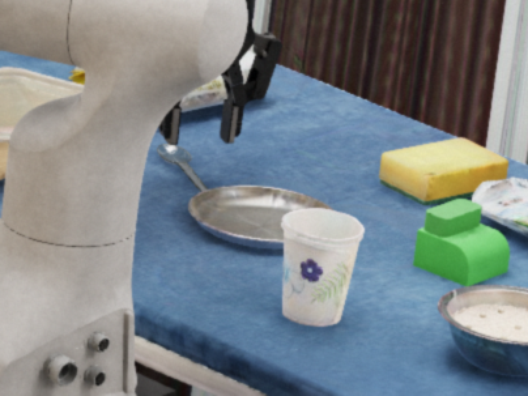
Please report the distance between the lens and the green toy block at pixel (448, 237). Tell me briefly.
The distance from the camera to the green toy block at pixel (448, 237) is 14.2 ft.
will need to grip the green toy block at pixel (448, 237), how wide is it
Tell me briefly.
Edge to edge, the green toy block at pixel (448, 237) spans 0.3 ft.
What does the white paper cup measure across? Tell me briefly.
Measured across, the white paper cup comes to 0.2 ft.
